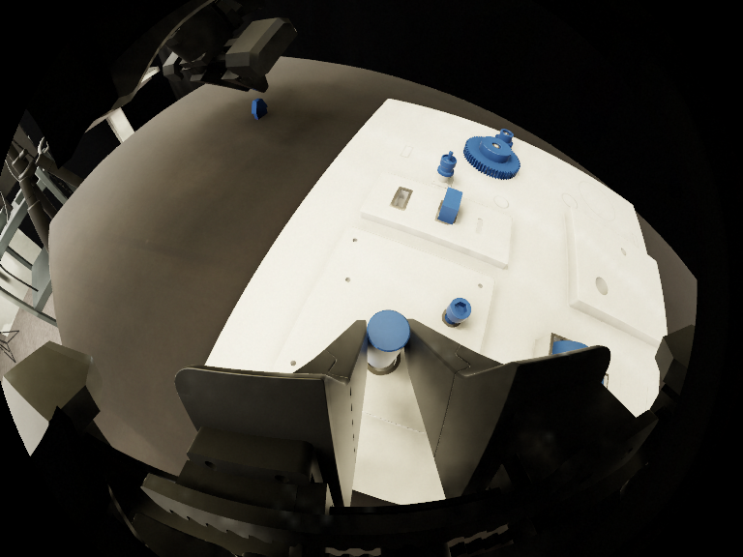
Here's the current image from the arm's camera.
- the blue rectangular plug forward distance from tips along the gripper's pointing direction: 3.4 inches
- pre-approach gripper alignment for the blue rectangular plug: right by 2.3 inches and up by 2.2 inches
